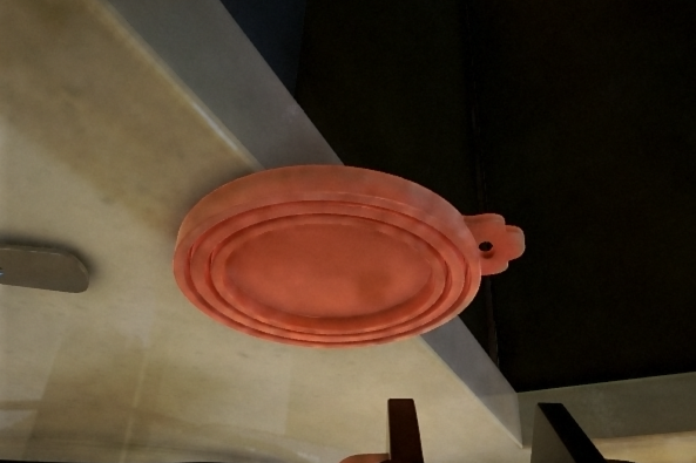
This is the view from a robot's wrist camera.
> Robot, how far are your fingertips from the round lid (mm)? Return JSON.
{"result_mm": 67}
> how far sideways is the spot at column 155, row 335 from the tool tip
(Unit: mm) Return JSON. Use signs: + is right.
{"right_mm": -116}
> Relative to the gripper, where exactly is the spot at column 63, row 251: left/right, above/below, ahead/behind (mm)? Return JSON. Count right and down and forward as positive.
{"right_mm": -123, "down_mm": -46, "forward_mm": 30}
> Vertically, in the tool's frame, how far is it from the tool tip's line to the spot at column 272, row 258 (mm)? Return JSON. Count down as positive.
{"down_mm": -45}
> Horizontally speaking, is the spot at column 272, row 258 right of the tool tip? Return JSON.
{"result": false}
